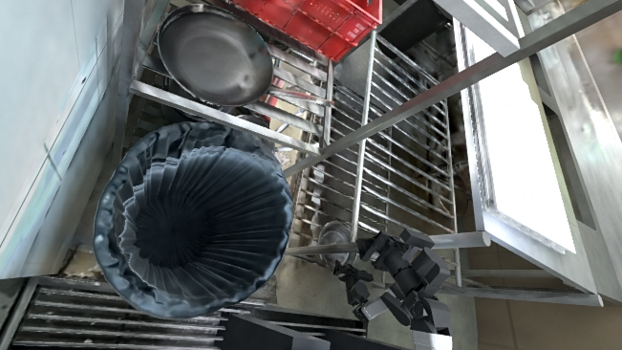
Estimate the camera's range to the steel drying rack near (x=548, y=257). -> Approximately 90.0 cm.
